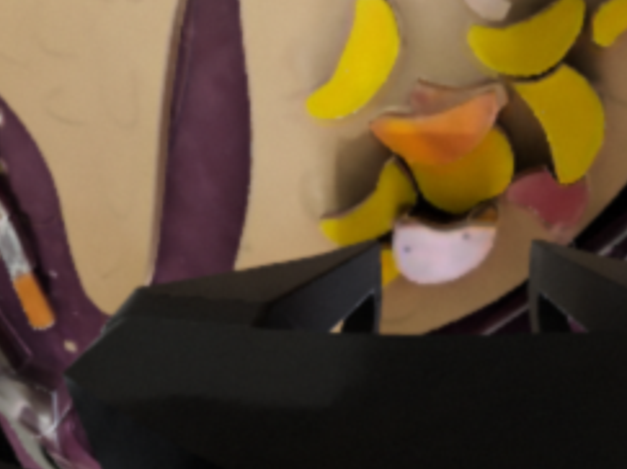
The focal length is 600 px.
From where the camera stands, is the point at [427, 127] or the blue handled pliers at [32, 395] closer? It looks like the point at [427, 127] is nearer.
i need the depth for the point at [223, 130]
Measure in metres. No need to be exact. The camera is 0.16 metres from the point at [223, 130].
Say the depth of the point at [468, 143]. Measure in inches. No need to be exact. About 5 inches from the camera.
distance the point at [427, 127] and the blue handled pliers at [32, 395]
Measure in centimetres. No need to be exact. The distance is about 18 centimetres.
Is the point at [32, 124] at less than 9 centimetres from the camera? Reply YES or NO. NO
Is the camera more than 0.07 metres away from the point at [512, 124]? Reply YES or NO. YES
